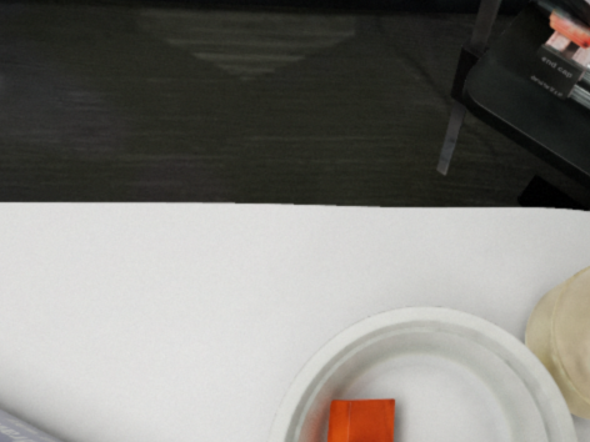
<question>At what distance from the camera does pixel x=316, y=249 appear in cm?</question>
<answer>30.4 cm</answer>
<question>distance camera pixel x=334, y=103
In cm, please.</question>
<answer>130.8 cm</answer>
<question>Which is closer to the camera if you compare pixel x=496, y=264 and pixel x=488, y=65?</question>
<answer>Pixel x=496, y=264</answer>
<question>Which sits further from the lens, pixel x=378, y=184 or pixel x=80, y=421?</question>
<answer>Pixel x=378, y=184</answer>
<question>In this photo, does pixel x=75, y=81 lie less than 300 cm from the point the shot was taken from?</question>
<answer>Yes</answer>
